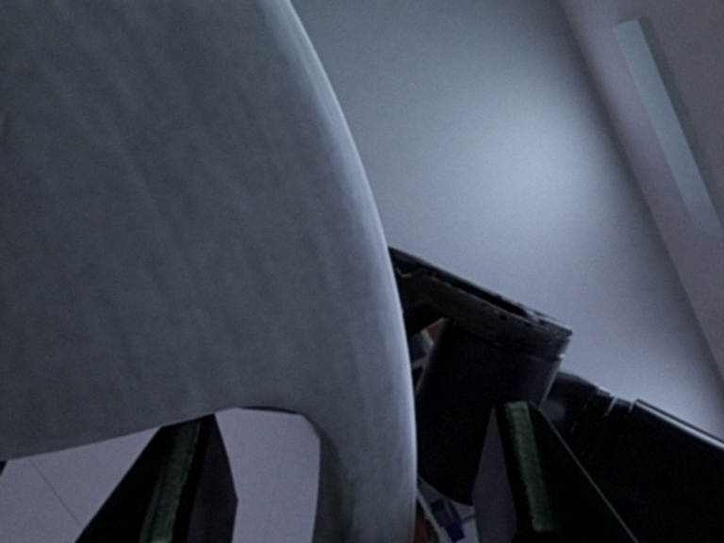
Query: What's the z-distance of the spot at pixel x=77, y=324 from the camera?
(A) 263 millimeters (B) 71 millimeters (C) 137 millimeters
Result: (B) 71 millimeters
Query: What's the z-distance of the spot at pixel x=7, y=194 from the camera?
(A) 68 millimeters (B) 37 millimeters
Result: (A) 68 millimeters
Query: What's the z-distance of the spot at pixel x=615, y=452 from the camera?
(A) 205 millimeters (B) 371 millimeters
Result: (B) 371 millimeters
Query: What's the z-distance of the spot at pixel x=11, y=311 from the camera?
(A) 104 millimeters (B) 34 millimeters (C) 71 millimeters (D) 49 millimeters
Result: (C) 71 millimeters
Query: What's the z-distance of the spot at pixel x=584, y=435 from the camera?
(A) 839 millimeters (B) 384 millimeters (C) 568 millimeters (D) 260 millimeters
Result: (B) 384 millimeters
Query: What's the z-distance of the spot at pixel x=315, y=135 from the camera?
(A) 50 millimeters (B) 104 millimeters (C) 34 millimeters (D) 72 millimeters
Result: (D) 72 millimeters
Query: Let me check the distance from the spot at pixel x=77, y=324 to the spot at pixel x=615, y=452.
(A) 183 millimeters (B) 365 millimeters (C) 91 millimeters (D) 46 millimeters
Result: (B) 365 millimeters
